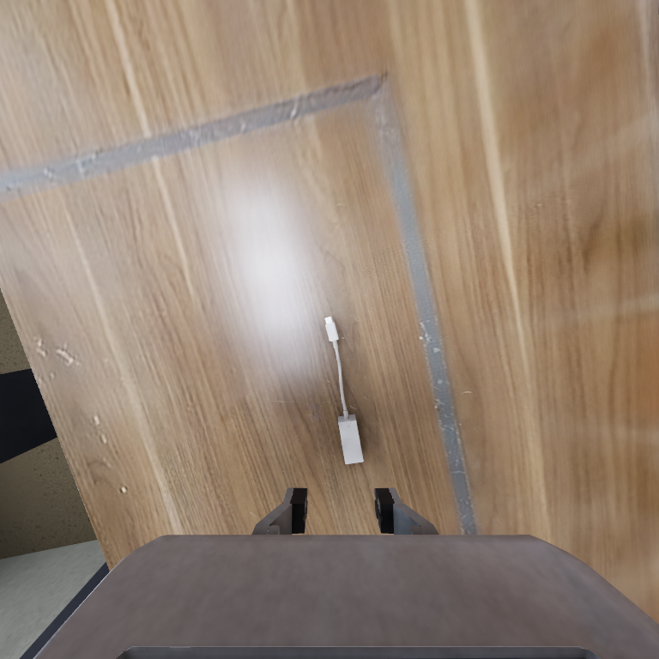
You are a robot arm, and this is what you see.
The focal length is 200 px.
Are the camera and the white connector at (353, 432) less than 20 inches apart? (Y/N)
Y
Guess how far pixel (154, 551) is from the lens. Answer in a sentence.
Judging by eye, pixel (154, 551) is 3.5 inches from the camera.
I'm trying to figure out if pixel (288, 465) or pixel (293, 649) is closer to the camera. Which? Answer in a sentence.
In the comparison between pixel (288, 465) and pixel (293, 649), the closer to the camera is pixel (293, 649).
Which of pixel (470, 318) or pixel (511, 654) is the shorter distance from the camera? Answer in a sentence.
Between pixel (470, 318) and pixel (511, 654), the one that comes first in depth is pixel (511, 654).
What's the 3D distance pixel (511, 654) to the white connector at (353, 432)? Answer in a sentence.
The segment joining pixel (511, 654) and the white connector at (353, 432) has a length of 6.4 inches.
